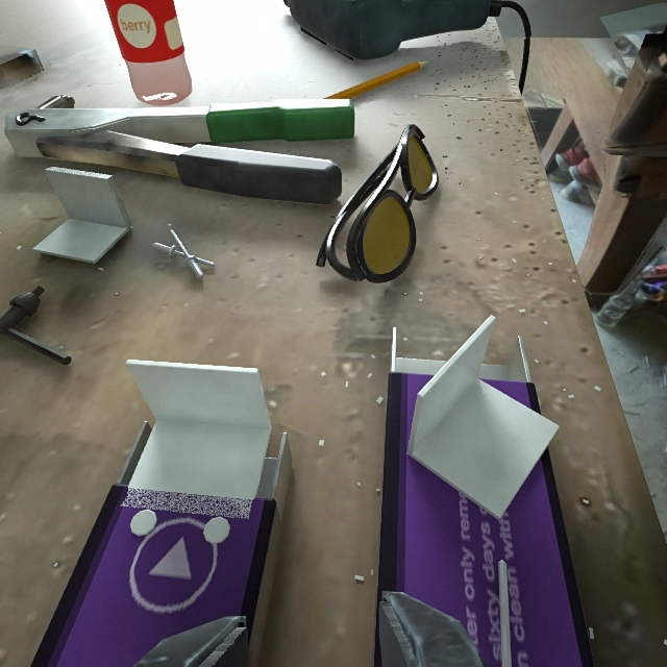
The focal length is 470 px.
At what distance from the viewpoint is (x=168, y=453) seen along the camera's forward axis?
16.0cm

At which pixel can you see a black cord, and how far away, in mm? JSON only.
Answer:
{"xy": [518, 8], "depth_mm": 509}

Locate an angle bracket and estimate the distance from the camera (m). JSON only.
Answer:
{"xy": [500, 433], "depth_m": 0.159}

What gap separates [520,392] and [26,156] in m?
0.39

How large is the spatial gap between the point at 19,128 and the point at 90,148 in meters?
0.06

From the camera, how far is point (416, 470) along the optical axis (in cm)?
15.3

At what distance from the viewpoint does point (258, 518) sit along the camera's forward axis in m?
0.14

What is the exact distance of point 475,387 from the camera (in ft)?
0.57

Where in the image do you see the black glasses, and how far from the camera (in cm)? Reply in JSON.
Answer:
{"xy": [376, 255], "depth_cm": 24.6}

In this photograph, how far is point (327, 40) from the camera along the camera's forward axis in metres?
0.51

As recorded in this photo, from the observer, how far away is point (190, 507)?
147mm

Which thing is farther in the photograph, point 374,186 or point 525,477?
point 374,186

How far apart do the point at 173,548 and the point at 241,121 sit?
31.0 cm

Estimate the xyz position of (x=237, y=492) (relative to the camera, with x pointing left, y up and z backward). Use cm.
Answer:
(3.1, -5.1, -15.0)

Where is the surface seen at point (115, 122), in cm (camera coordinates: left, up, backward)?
(16.2, 15.6, -34.7)

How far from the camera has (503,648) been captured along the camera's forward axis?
11.6 centimetres

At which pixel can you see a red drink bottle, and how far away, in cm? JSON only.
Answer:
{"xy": [154, 75], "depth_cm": 39.7}

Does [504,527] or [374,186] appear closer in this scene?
[504,527]

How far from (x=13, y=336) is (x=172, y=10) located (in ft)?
1.00

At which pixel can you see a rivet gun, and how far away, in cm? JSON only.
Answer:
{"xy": [202, 166], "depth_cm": 30.2}

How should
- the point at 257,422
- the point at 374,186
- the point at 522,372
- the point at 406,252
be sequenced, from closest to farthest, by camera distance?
the point at 257,422, the point at 522,372, the point at 406,252, the point at 374,186

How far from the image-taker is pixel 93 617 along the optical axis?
12.7cm
